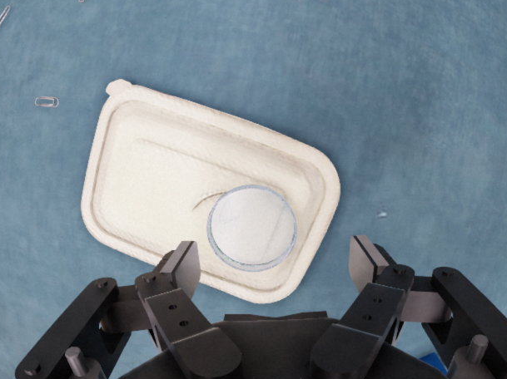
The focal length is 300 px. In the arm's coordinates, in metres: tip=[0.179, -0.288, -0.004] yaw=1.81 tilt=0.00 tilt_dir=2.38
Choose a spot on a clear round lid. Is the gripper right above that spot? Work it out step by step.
Clear round lid: at (258, 240)
Spot straight below the gripper: (273, 220)
Offset right in the image: about -0.011 m
Offset up in the image: about -0.015 m
Image right, in the arm's axes = (cos(yaw), sin(yaw)) = (cos(1.81), sin(1.81)) = (-0.237, 0.972)
Image up, in the arm's axes = (-sin(yaw), cos(yaw)) = (-0.972, -0.237)
Move = offset right * image right + offset up * image up = -0.011 * (-0.237, 0.972) + (-0.015) * (-0.972, -0.237) = (0.017, -0.007) m
Target = tip + move = (0.179, -0.288) + (0.017, -0.007) = (0.196, -0.295) m
Distance to move = sqrt(0.017^2 + (-0.007)^2) = 0.018 m
Lined up (within 0.02 m)? 0.018 < 0.02, so yes
